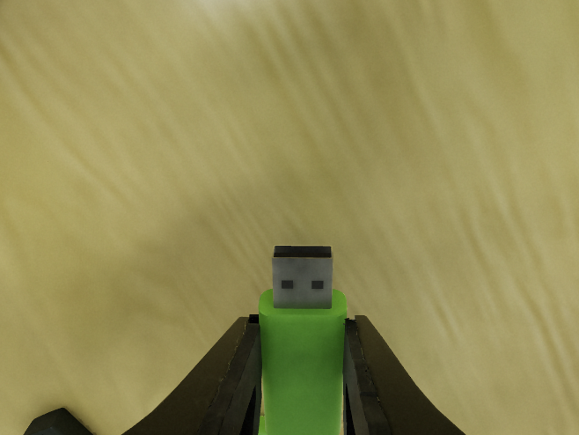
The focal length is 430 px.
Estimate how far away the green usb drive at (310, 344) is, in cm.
8.8
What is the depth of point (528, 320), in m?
0.151
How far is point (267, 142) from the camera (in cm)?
12.8
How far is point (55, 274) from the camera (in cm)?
15.0
